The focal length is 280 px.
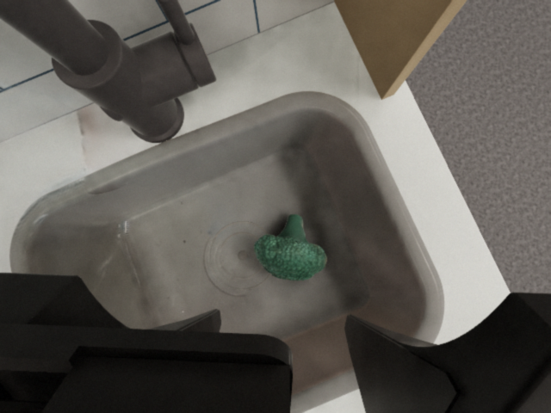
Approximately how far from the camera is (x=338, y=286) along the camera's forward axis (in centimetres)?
23.1

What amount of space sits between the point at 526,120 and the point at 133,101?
1068mm

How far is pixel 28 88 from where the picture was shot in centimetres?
15.7

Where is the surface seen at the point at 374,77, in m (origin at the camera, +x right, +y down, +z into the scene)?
(0.063, -0.082, 0.175)

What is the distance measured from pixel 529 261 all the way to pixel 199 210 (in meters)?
0.952

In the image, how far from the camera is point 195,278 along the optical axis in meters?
0.237

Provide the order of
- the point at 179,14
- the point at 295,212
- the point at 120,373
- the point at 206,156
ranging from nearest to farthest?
the point at 120,373, the point at 179,14, the point at 206,156, the point at 295,212

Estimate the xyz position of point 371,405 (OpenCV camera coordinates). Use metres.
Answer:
(0.039, 0.082, 0.113)

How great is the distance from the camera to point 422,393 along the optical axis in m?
0.076

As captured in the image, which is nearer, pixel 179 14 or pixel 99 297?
pixel 179 14

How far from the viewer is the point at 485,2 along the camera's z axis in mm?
848

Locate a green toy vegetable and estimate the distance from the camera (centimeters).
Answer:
[294,260], 18.8 centimeters

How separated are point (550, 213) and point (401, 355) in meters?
1.014

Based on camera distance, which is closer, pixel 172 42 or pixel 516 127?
pixel 172 42

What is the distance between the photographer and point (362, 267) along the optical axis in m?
0.228

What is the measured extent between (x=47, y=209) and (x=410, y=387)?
215 millimetres

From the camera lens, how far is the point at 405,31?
0.132 metres

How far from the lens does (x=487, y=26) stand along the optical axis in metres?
0.841
